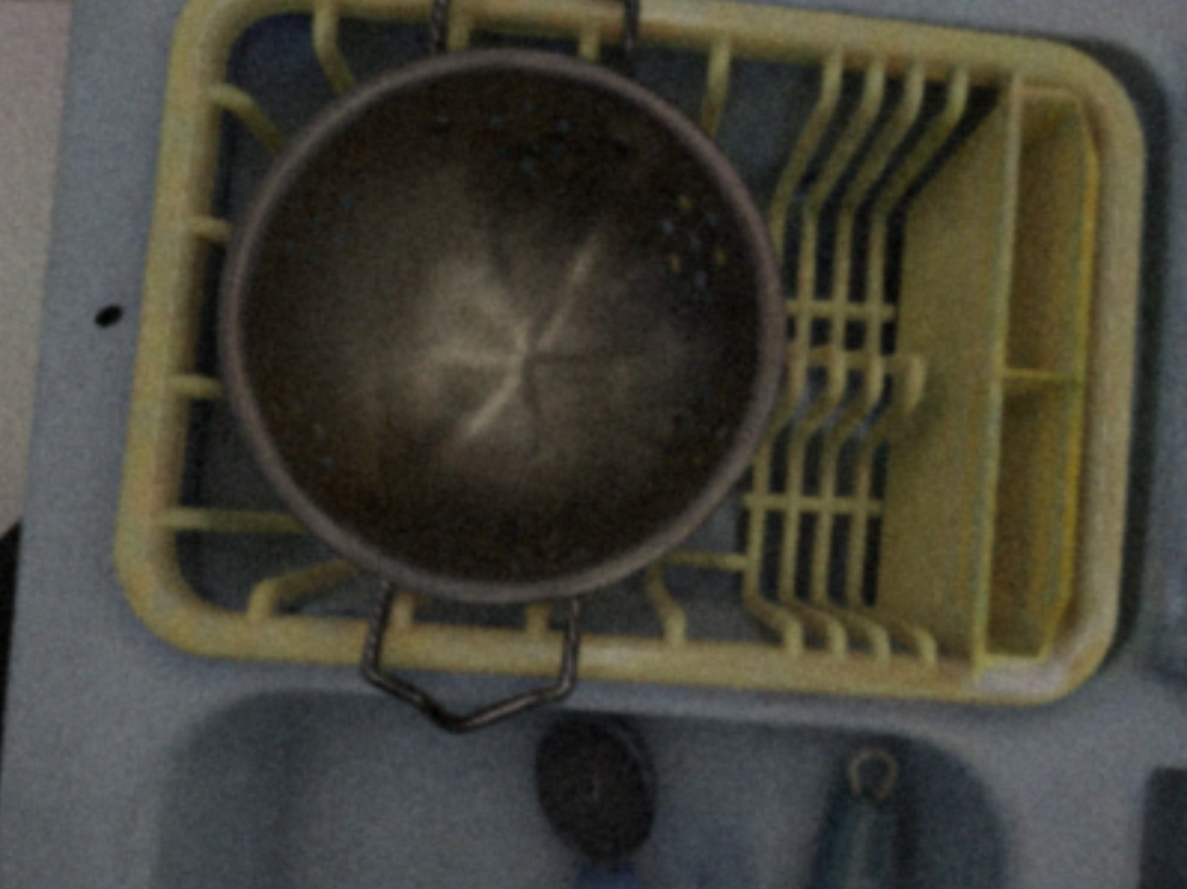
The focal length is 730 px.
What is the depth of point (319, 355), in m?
0.14
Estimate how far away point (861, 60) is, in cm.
14.3
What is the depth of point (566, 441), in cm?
15.7
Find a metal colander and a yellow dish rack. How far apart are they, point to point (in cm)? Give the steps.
Metal colander: at (415, 334), depth ≈ 15.6 cm
Yellow dish rack: at (1024, 572), depth ≈ 14.4 cm
Difference in the image plane ≈ 13.4 cm
Depth difference = 15.6 - 14.4 = 1.2 cm
Straight-line distance = sqrt(difference in the image plane^2 + depth difference^2) = sqrt(13.4^2 + 1.2^2) = 13.5 cm
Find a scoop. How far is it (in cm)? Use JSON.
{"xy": [617, 813], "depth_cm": 19.0}
